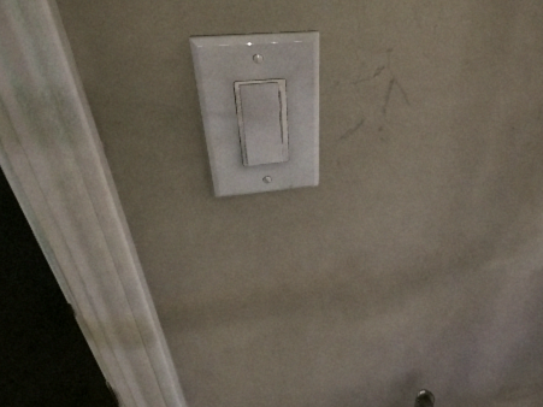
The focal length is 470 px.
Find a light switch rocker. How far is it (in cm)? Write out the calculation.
Pixel: (253, 118)
Edges: (243, 125), (280, 121)
Apparent size = sqrt((280 - 243)**2 + (125 - 121)**2) = 37 px
Actual size ~ 2.5 cm
Depth = focal length * actual size / apparent size = 470 * 2.5 / 37 = 31.8 cm
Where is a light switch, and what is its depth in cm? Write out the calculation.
Pixel: (236, 54)
Edges: (202, 115), (318, 111)
Apparent size = sqrt((318 - 202)**2 + (115 - 111)**2) = 116 px
Actual size ~ 7.7 cm
Depth = focal length * actual size / apparent size = 470 * 7.7 / 116 = 31.2 cm
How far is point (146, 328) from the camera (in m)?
0.404
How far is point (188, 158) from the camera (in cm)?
33.1
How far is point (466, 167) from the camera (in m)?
0.394
